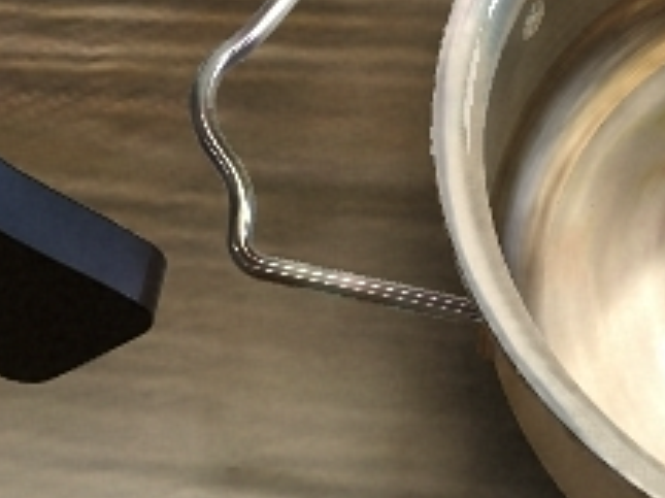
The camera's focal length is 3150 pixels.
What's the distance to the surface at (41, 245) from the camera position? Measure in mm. 266 millimeters
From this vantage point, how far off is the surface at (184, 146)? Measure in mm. 329 millimeters
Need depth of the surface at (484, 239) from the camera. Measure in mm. 287 millimeters
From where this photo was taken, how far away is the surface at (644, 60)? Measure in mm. 333 millimeters
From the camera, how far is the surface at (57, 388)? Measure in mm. 314 millimeters
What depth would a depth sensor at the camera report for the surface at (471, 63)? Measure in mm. 297 millimeters
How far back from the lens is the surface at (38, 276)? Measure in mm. 269 millimeters
